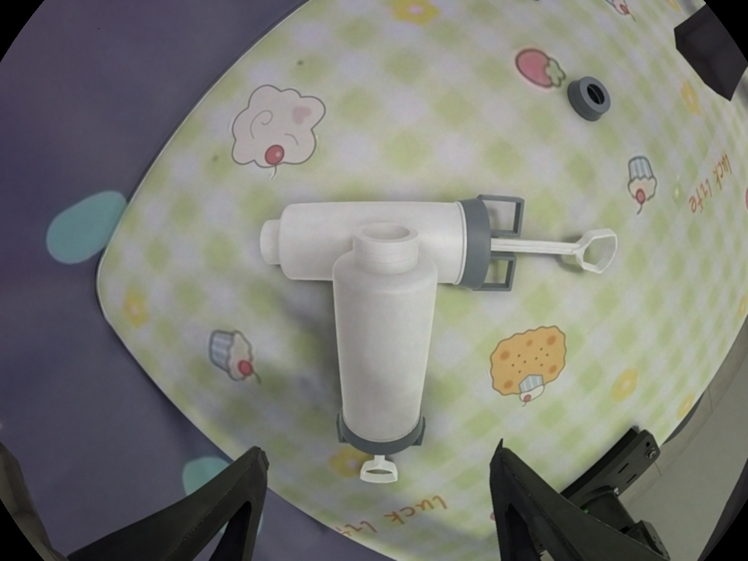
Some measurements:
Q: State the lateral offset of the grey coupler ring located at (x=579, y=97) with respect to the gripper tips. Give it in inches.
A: 6 inches to the right
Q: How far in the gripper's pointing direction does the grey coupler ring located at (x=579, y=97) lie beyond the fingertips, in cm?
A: 13 centimetres
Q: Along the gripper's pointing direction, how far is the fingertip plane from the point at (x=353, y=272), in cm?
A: 5 centimetres
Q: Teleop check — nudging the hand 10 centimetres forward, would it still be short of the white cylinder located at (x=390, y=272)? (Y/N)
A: N
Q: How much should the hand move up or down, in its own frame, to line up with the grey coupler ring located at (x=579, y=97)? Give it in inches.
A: 6 inches up
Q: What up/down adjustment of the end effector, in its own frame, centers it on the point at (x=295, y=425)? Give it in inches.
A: 4 inches down
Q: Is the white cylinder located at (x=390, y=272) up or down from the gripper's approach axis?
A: up
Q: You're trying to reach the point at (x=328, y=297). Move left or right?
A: left
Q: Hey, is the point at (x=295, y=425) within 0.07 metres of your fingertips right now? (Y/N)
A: N
